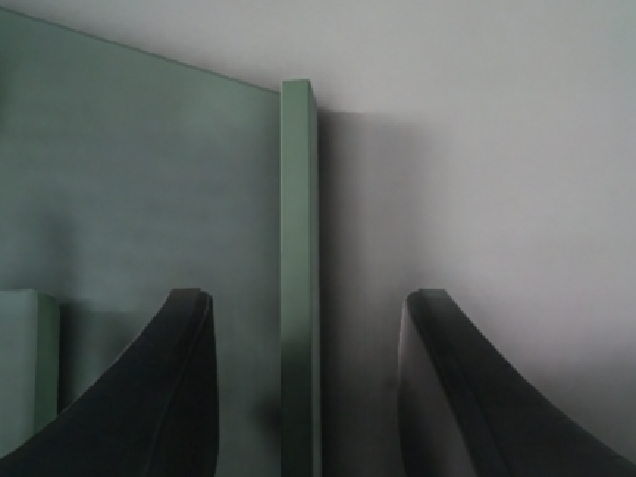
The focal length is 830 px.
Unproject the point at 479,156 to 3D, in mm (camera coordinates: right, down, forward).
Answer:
(28, -14, 146)

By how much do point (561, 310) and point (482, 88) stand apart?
42mm

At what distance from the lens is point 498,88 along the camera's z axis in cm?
14.9

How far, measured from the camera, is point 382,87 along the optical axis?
151 mm

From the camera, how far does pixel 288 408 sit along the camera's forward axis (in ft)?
0.412

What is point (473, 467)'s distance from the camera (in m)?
0.078

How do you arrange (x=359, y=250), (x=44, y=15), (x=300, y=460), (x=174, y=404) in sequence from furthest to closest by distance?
(x=44, y=15) > (x=359, y=250) > (x=300, y=460) > (x=174, y=404)

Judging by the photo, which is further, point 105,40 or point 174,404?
point 105,40

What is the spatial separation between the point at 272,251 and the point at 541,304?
0.045m

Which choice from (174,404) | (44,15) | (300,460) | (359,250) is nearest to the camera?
(174,404)

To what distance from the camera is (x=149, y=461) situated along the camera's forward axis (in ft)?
0.256

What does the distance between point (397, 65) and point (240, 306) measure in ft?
0.172

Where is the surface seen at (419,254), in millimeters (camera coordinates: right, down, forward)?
(17, 3, 142)

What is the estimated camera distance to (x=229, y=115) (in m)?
0.148

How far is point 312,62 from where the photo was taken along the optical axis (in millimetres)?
155

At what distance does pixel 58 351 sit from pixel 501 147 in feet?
0.271

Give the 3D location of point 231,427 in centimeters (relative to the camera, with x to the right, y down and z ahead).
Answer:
(-1.4, 3.0, 13.3)

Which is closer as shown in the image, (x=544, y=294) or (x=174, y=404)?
(x=174, y=404)

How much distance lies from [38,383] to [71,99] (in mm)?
53

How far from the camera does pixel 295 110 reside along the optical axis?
5.47 inches

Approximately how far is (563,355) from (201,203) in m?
0.065

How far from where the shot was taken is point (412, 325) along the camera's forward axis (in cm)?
11.1

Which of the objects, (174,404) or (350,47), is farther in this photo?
(350,47)
